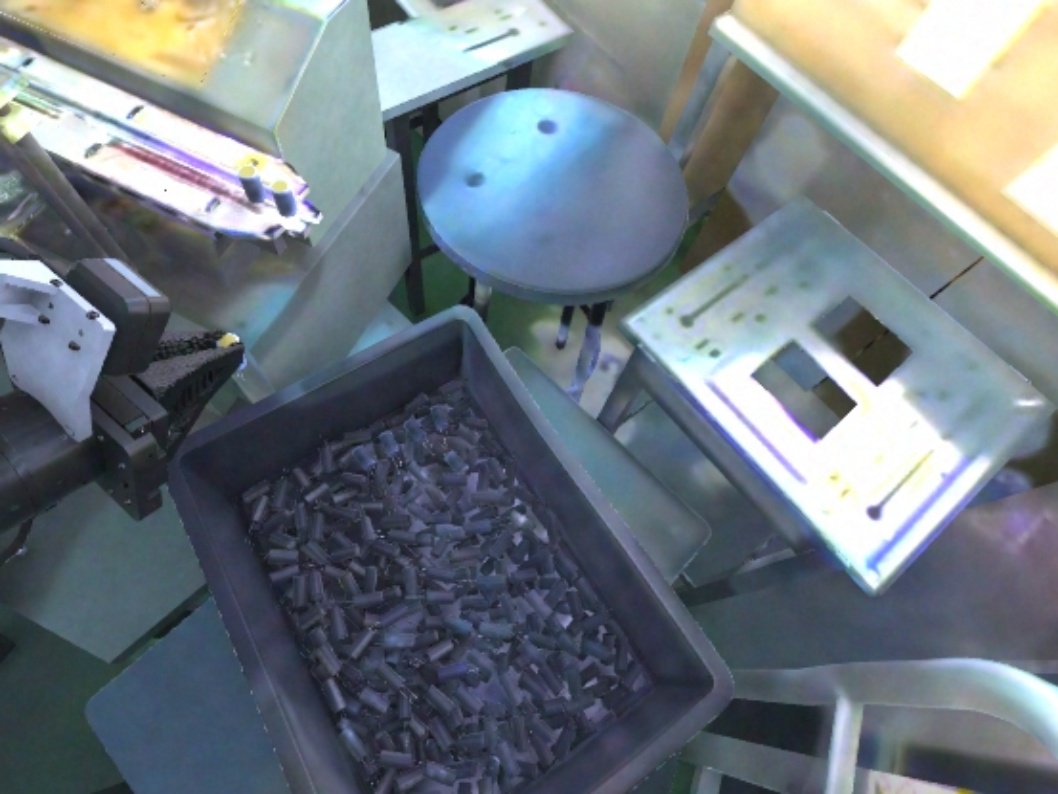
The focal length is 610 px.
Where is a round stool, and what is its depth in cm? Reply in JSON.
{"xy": [523, 192], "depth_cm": 74.6}
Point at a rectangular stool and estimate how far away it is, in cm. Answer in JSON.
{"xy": [840, 479], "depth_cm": 61.2}
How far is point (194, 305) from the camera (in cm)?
53.1
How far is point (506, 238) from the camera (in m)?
0.709
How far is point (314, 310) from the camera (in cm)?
59.8
